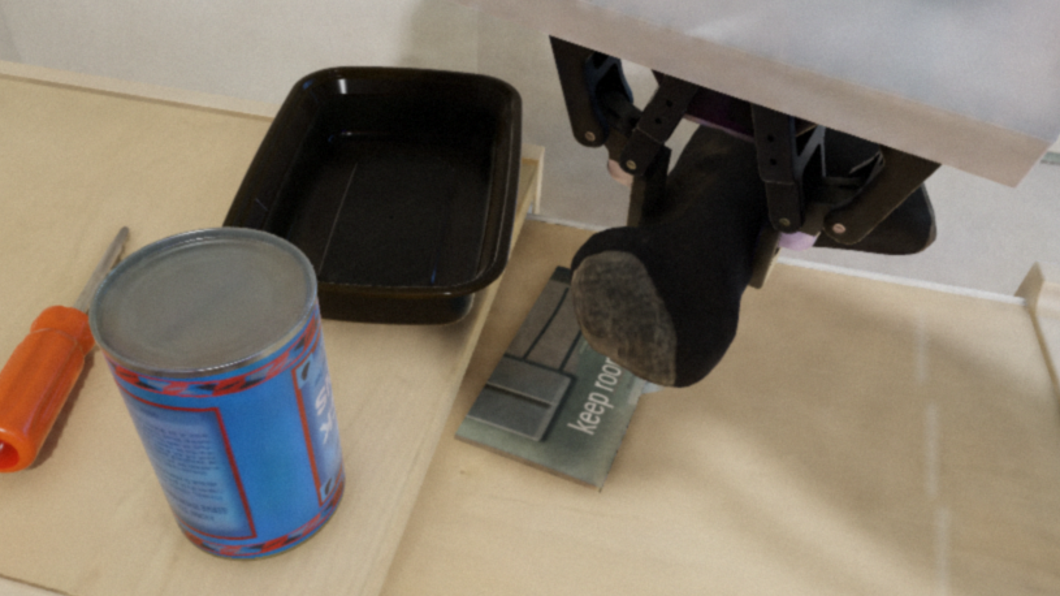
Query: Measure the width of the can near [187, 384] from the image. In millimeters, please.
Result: Around 70 mm
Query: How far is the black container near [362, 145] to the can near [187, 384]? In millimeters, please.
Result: Around 330 mm
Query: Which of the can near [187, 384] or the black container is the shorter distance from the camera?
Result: The can
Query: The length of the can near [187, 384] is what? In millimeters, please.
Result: Around 131 mm
